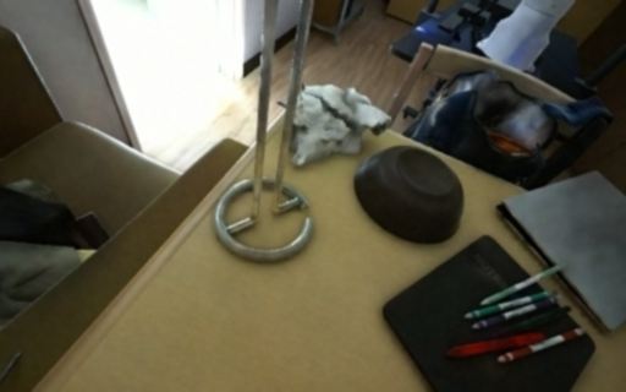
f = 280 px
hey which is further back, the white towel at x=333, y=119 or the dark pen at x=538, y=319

The white towel.

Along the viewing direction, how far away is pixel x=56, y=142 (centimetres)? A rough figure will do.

77 centimeters.

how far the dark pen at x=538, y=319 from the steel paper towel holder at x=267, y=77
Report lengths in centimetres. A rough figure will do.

46 centimeters.

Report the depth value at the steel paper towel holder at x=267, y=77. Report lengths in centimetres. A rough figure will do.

23 centimeters.

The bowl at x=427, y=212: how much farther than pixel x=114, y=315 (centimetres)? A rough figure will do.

12 centimeters.

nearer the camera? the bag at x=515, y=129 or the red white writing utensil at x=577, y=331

The red white writing utensil.

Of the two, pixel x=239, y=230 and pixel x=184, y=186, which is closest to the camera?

Pixel x=239, y=230.

